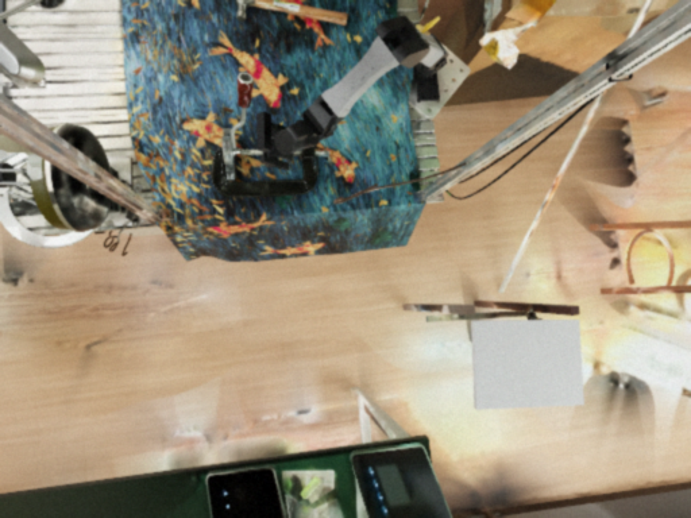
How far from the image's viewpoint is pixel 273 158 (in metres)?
1.09

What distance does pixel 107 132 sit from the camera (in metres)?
1.15

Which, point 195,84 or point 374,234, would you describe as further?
point 374,234

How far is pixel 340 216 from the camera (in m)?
1.25

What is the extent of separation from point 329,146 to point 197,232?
46.8 centimetres

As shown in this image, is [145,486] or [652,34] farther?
[145,486]

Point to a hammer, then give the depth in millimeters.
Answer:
(266, 4), 1226 millimeters

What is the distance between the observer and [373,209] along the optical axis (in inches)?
49.33

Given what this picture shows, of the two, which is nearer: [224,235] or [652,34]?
[652,34]

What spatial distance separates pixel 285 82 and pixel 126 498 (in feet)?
4.01

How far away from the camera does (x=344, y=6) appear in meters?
1.28

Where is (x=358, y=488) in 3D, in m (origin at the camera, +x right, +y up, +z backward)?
(0.036, -0.650, -1.170)

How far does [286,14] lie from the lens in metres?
1.25

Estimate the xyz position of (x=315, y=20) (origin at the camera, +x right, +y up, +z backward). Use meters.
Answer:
(-0.093, 0.727, -1.265)

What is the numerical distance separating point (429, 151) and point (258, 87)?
0.55 metres

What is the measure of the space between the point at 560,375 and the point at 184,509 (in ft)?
3.85

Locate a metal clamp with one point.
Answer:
(246,87)

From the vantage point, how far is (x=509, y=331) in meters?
1.31

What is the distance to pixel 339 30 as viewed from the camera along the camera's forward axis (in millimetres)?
1275
